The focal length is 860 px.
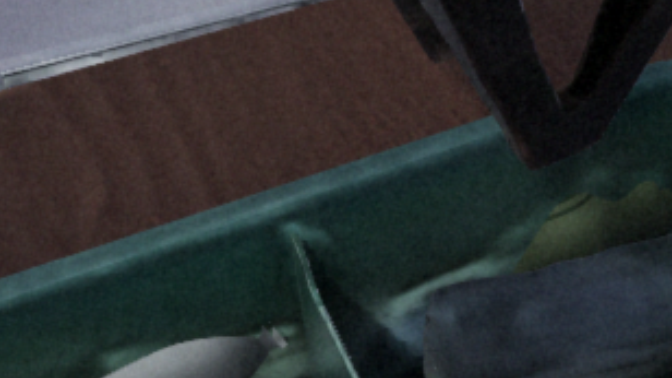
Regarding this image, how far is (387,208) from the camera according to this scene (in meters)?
0.185

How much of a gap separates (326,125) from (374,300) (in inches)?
4.34

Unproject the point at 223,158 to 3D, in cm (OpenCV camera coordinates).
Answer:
(-3.7, -1.0, 29.6)

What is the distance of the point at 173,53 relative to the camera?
0.331 m

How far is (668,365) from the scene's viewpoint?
0.213 metres

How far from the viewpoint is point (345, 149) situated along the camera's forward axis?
29.6 centimetres

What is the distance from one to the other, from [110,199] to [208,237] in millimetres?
126

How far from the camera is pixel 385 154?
179 millimetres

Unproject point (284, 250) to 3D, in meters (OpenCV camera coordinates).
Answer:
(-0.010, 0.013, 0.181)

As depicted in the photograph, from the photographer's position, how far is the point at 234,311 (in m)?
0.188

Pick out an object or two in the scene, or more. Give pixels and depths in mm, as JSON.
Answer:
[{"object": "blue-grey rolled underwear", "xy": [618, 296], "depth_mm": 198}]

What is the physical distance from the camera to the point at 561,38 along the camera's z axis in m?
0.330

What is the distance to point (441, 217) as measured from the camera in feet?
0.638
